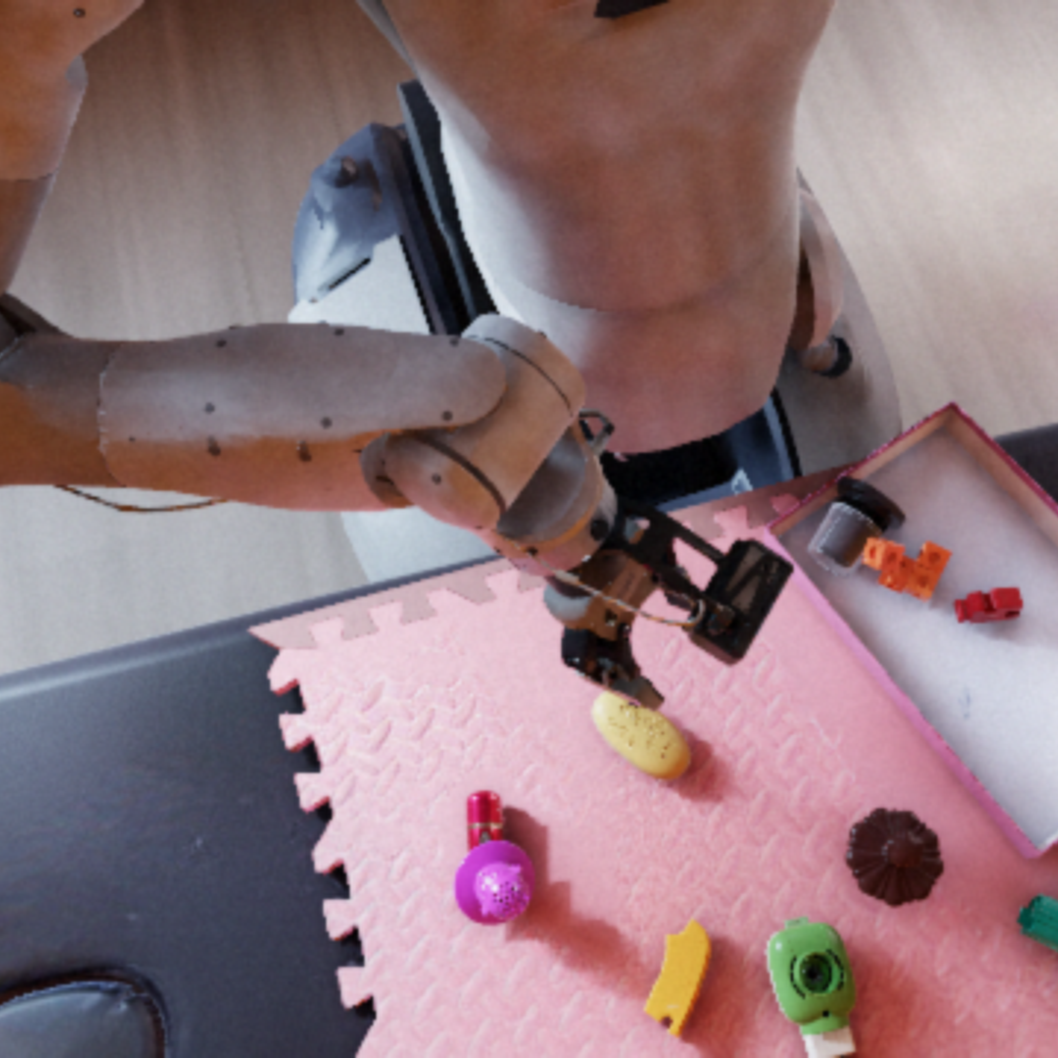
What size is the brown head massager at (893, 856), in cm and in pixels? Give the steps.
Actual size ~ 6.5 cm
Endpoints: (893, 808), (893, 908)
Apparent size = 908 - 808 = 100 px
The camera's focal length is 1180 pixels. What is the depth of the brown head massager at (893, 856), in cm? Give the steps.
Distance from the camera = focal length * actual size / apparent size = 1180 * 6.5 / 100 = 76.7 cm
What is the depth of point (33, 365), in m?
0.626
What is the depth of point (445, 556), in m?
1.145
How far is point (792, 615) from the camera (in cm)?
90.6
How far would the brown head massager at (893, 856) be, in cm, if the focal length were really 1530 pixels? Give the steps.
Distance from the camera = focal length * actual size / apparent size = 1530 * 6.5 / 100 = 99.5 cm
